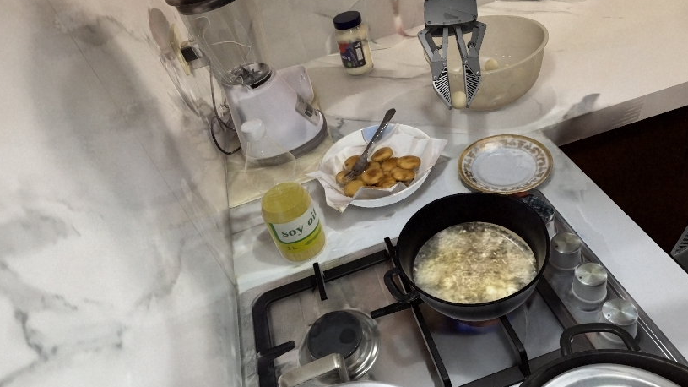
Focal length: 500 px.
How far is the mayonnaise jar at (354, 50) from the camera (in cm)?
118.4
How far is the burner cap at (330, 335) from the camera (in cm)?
68.2
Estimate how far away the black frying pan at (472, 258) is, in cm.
60.5
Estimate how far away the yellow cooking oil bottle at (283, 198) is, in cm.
73.0
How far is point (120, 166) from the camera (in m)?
0.521
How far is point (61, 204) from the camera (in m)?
0.387
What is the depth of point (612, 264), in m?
0.678
